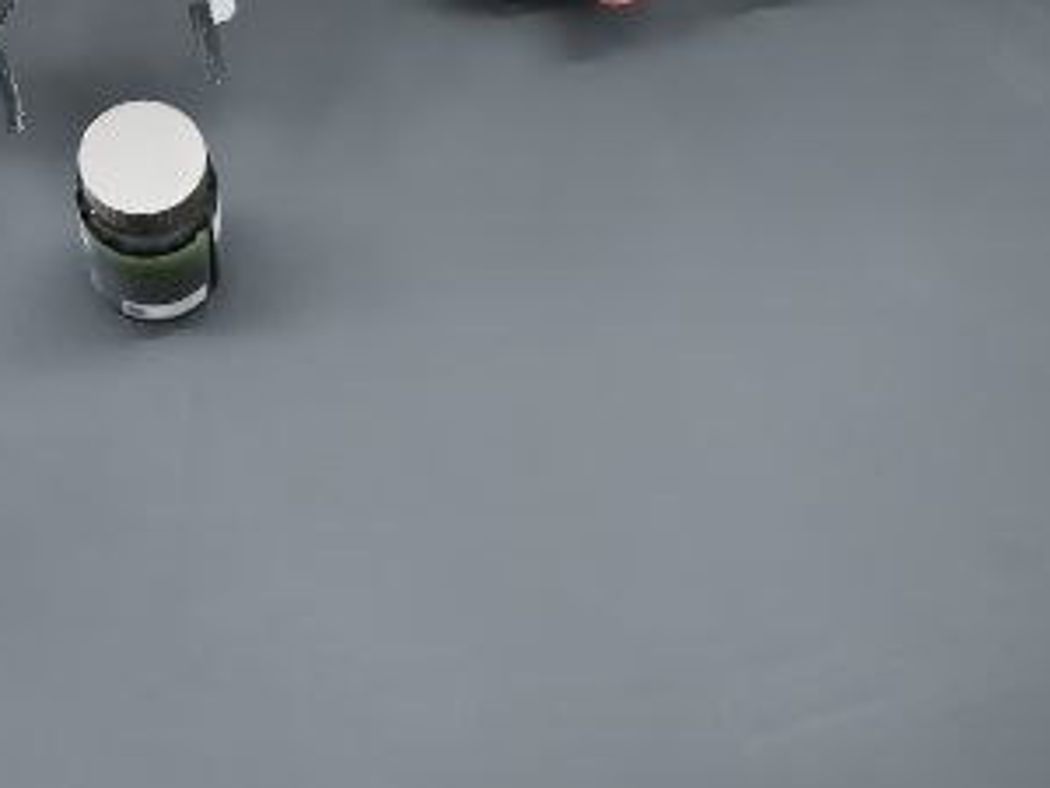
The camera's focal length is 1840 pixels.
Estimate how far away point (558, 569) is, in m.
0.842
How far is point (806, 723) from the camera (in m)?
0.819
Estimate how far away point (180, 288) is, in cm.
84.6
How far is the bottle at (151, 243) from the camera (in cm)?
83.6
